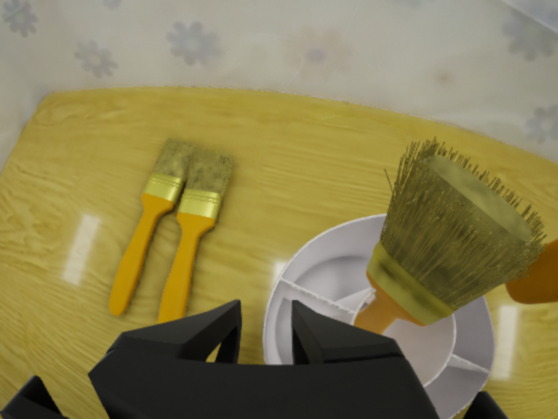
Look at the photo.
For alignment with the spot at <95, 356>, what lateral step should the arm take?
=> left: 165 mm
In the hand cam, gripper up or down to aim squarely at the spot at <227, 223>?
=> up
If we only count the gripper's forward direction, how far is the spot at <95, 356> from the fingertips?
=> 50 mm
Distance between end-effector fingertips and the spot at <62, 260>?
=> 246 mm
Tell me how much farther the gripper must advance to line up with the spot at <227, 223>.
=> 120 mm
how far left or right do the fingers have to go to be in line with the spot at <227, 223>
=> left: 39 mm
